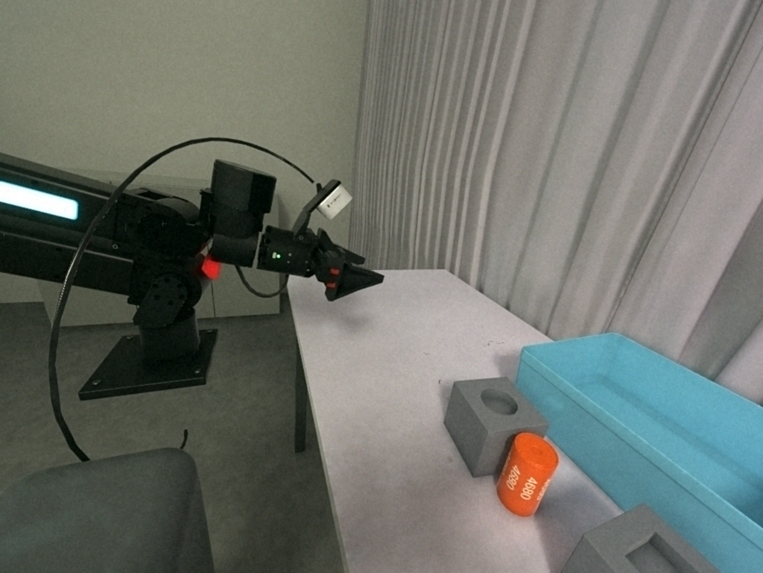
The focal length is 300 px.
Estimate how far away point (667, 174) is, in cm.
53.4
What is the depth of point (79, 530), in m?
0.21
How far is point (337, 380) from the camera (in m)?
0.53
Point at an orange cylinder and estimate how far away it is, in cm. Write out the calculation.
Location: (516, 484)
Opposite edges: (508, 510), (542, 438)
Span in pixels = √((542 − 508)² + (510 − 438)²) = 80 px
Physical span ≈ 9.2 cm
Distance = focal length × physical span ÷ span in pixels = 300 × 9.2 ÷ 80 = 34.5 cm
